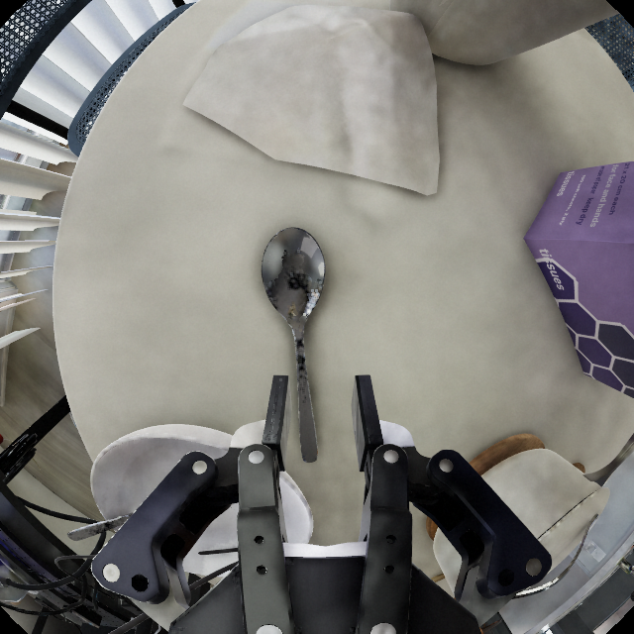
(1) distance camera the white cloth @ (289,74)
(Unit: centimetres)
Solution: 14.8
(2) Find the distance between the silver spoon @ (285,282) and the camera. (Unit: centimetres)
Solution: 19.3
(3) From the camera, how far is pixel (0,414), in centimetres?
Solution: 88.2
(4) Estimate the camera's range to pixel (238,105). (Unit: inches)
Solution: 6.2
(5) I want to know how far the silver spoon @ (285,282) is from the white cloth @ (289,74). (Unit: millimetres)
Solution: 144
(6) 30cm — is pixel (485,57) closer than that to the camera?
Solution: Yes.
